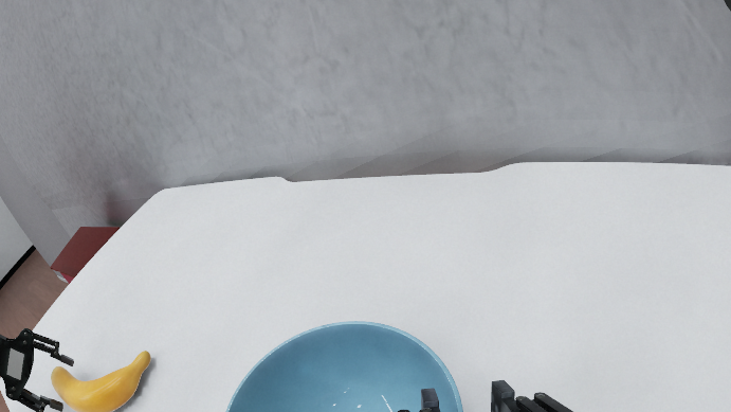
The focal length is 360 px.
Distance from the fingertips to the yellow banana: 37.3 cm.
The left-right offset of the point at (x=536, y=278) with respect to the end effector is 10.0 cm right.
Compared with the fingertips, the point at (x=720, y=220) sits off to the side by 34.1 cm right.
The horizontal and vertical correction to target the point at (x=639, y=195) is 26.3 cm right and 14.1 cm up.
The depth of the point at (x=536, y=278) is 31.6 cm.
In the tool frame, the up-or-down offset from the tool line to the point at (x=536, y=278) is 5.4 cm up.
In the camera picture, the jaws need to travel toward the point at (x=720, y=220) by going up.
